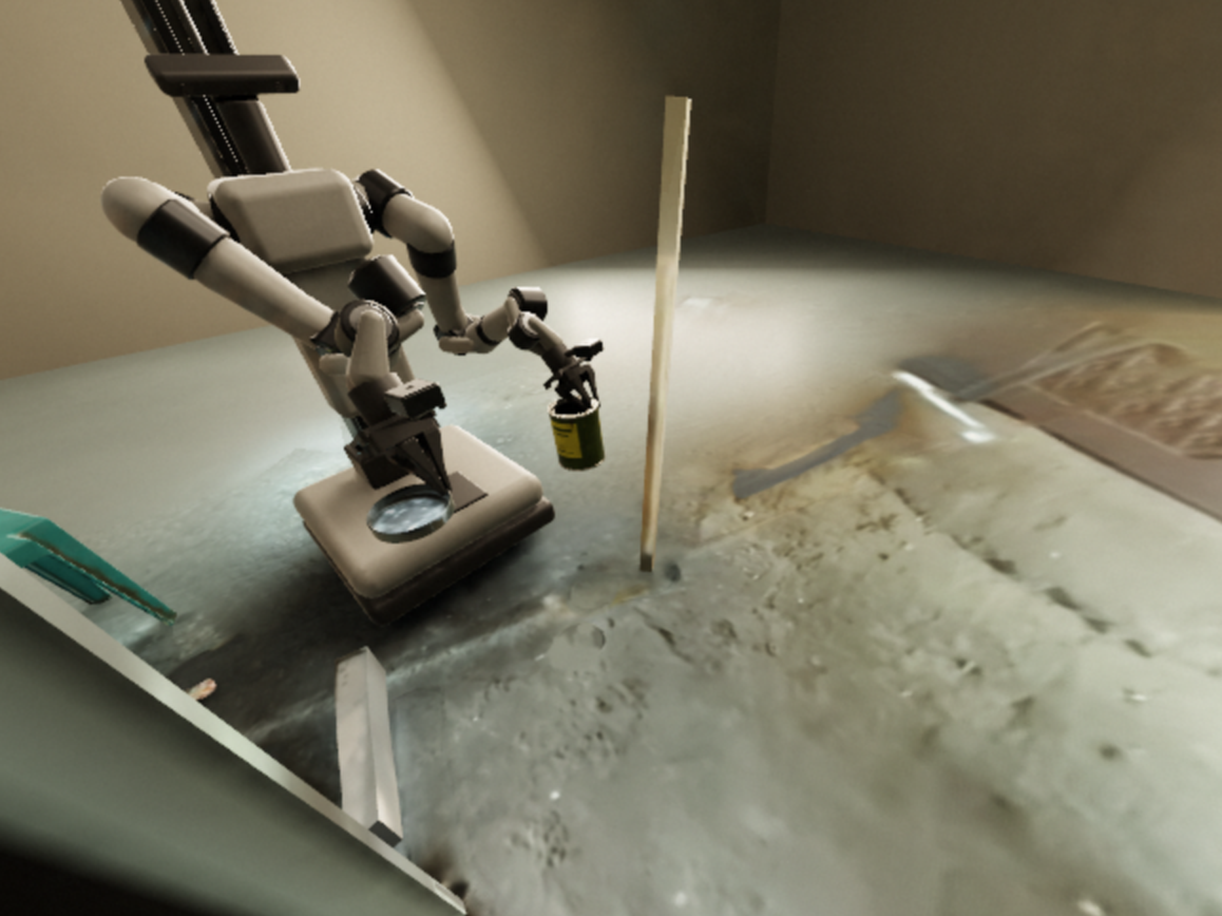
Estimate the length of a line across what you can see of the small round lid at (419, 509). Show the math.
True size ≈ 9.6 cm
Edge pixels: (368, 527), (452, 499)
Size in pixels = √((452 − 368)² + (527 − 499)²) = 89 px
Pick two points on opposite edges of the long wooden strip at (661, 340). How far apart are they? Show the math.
True size ≈ 88.5 cm
Edge pixels: (646, 571), (678, 97)
Size in pixels = √((678 − 646)² + (571 − 97)²) = 475 px
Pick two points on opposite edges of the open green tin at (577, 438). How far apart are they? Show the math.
True size ≈ 15.1 cm
Edge pixels: (572, 403), (582, 470)
Size in pixels = √((582 − 572)² + (470 − 403)²) = 68 px
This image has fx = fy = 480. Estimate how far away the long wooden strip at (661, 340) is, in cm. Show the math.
Depth = focal length × true size ÷ size in pixels = 480 × 88.5 ÷ 475 = 89.4 cm
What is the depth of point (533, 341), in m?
0.93
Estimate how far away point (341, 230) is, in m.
0.83
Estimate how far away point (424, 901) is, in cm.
58.5
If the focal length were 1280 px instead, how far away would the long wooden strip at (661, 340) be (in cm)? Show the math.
Depth = focal length × true size ÷ size in pixels = 1280 × 88.5 ÷ 475 = 238.5 cm
